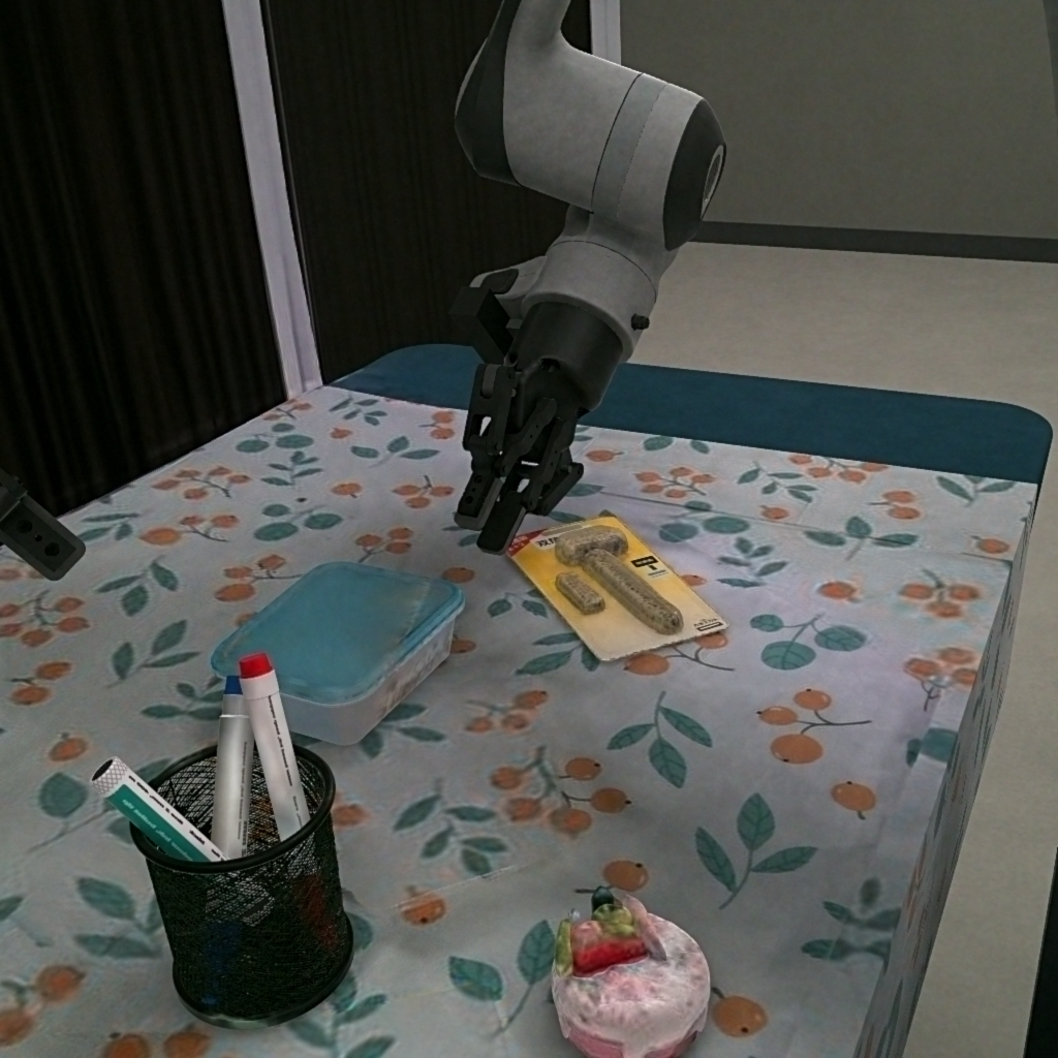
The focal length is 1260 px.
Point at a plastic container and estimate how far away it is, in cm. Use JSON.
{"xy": [315, 719], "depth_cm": 74.0}
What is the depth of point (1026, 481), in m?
1.02
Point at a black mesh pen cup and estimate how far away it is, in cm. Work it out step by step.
Location: (259, 1005)
Edge pixels: (160, 912), (337, 861)
Size in the image = sqrt((337 - 160)^2 + (912 - 861)^2) = 184 px
Physical size ≈ 8.7 cm
Distance from the camera = focal length * physical size / size in the image = 1260 * 8.7 / 184 = 59.6 cm
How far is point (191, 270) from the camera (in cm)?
145.0
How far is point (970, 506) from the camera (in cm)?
98.5
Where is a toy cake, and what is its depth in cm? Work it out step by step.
Location: (656, 989)
Edge pixels: (551, 971), (708, 971)
Size in the image = 708 - 551 = 157 px
Physical size ≈ 6.7 cm
Distance from the camera = focal length * physical size / size in the image = 1260 * 6.7 / 157 = 53.8 cm
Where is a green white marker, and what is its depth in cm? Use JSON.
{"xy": [164, 816], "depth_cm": 54.0}
